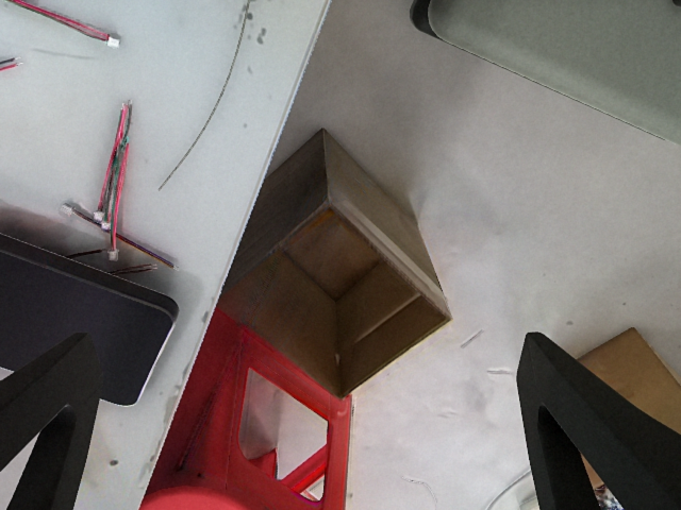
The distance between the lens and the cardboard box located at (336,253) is 1183mm.
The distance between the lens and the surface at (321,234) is 1162mm.
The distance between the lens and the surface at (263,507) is 864mm.
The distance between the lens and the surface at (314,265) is 1192mm.
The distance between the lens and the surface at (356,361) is 1024mm.
